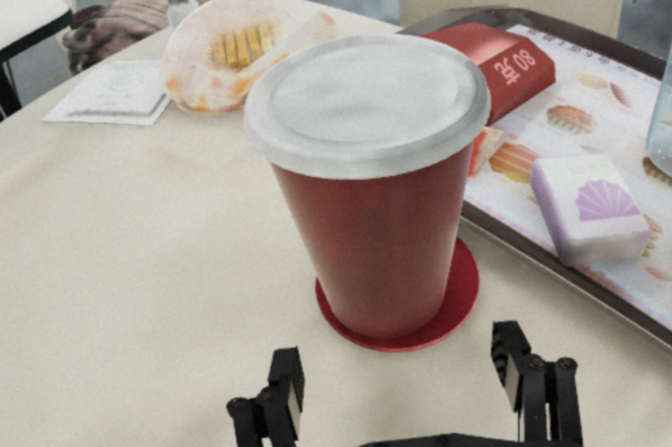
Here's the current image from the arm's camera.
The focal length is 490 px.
### Side offset from my fingertips to the white paper at pixel (135,89)? Roughly is fine.
left: 24 cm

### If the end effector wanted to touch the point at (366,102), how should it shift along each of its own axes? Roughly is fine.
left: 1 cm, up: 8 cm and forward: 3 cm

### What distance is the point at (253,137) from the robot's fingertips? Roughly is fine.
9 cm

### To center the point at (414,138) on the gripper's axis, what sideways and vertical motion is required? Roughly is fine.
right: 0 cm and up: 8 cm

### Depth of the white paper at pixel (135,89) from the viewer? Roughly is fine.
45 cm

### you need to point at the white paper at pixel (135,89) - up or down in your camera picture?
up

